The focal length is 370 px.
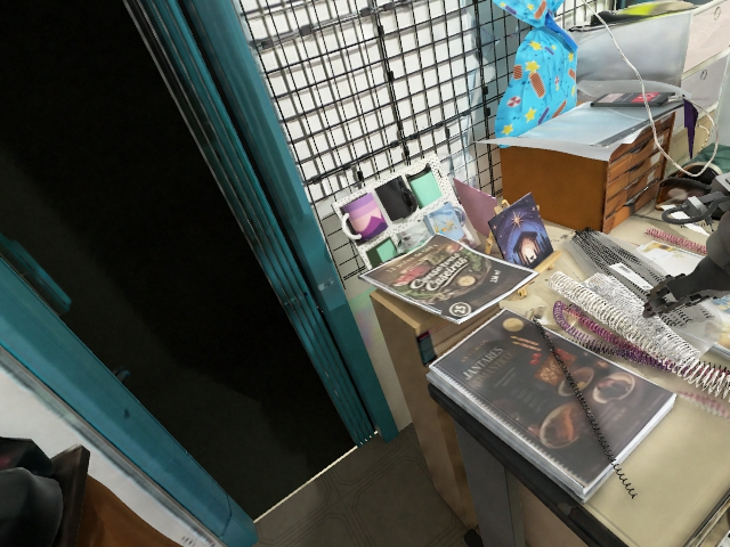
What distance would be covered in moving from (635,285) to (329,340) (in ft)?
2.571

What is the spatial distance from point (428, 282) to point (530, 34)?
0.673 m

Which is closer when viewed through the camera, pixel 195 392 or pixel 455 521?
pixel 455 521

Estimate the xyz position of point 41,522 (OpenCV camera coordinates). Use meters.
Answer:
(-0.532, 0.410, 0.607)

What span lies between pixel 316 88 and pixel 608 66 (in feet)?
2.613

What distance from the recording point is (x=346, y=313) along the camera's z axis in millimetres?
1070

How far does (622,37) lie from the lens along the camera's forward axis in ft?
3.059

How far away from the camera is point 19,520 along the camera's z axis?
0.579 metres

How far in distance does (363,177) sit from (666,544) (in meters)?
0.831

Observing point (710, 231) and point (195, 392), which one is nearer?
point (710, 231)

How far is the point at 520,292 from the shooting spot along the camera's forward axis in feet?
2.671

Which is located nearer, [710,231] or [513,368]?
[513,368]

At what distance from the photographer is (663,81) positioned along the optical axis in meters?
0.909

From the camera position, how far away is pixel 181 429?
174.9cm

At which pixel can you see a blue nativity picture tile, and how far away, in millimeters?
(528, 230), 818 millimeters

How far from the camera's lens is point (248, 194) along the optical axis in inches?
33.91

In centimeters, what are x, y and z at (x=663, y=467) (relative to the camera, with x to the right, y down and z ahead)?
(39.6, 25.8, 49.0)

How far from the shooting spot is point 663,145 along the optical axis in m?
0.910
